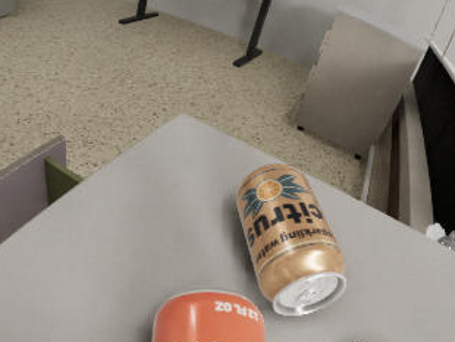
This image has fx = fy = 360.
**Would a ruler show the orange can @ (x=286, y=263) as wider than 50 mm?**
yes

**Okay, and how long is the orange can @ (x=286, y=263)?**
approximately 122 mm

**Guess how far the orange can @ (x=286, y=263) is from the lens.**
approximately 225 mm

